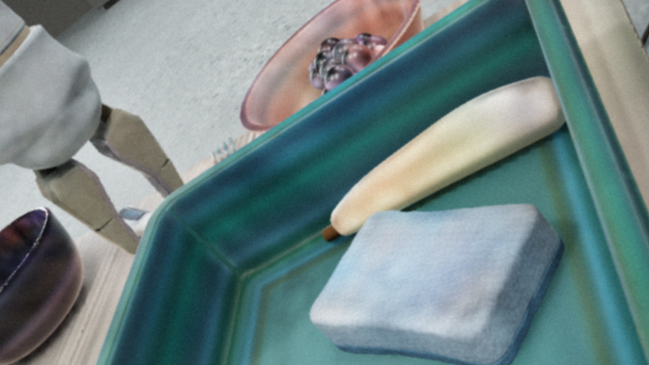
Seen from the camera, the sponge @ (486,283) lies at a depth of thirty-four centimetres.
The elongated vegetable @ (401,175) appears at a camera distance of forty-five centimetres.
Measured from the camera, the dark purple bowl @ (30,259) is sixty-four centimetres away.
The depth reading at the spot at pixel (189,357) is forty-five centimetres.
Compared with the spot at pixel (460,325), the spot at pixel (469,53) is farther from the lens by eleven centimetres.
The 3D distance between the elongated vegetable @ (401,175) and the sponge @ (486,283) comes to twelve centimetres.
